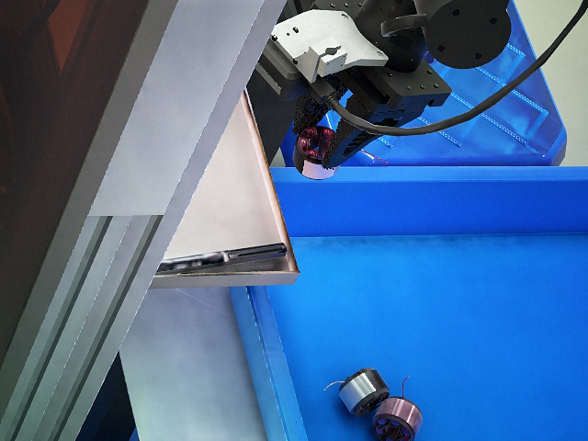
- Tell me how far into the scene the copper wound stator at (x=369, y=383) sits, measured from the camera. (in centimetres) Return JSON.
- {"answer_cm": 160}
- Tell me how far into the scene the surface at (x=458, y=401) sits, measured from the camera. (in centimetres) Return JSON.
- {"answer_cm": 166}
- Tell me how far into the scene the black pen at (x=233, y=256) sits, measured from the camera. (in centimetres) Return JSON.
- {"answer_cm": 150}
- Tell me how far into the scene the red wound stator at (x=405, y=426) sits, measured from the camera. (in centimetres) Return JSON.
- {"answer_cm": 159}
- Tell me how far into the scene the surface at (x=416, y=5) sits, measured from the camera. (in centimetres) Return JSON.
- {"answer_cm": 137}
